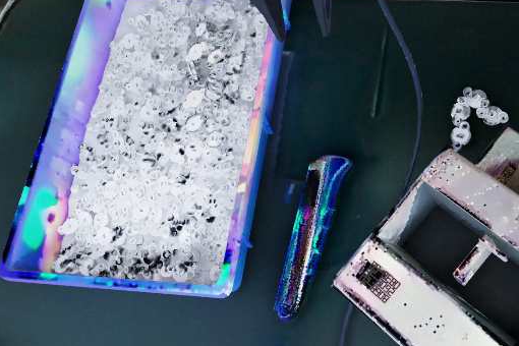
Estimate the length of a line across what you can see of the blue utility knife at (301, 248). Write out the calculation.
Physical size ≈ 15.4 cm
Edge pixels: (278, 315), (335, 154)
Size in pixels = √((335 − 278)² + (315 − 154)²) = 171 px
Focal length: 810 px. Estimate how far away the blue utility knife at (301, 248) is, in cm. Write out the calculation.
Distance = focal length × physical size ÷ size in pixels = 810 × 15.4 ÷ 171 = 72.9 cm
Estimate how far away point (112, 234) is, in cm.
81.1
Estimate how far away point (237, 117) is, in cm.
80.6
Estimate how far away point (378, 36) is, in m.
0.831
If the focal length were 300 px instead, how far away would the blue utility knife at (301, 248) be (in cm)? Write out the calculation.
Distance = focal length × physical size ÷ size in pixels = 300 × 15.4 ÷ 171 = 27.0 cm
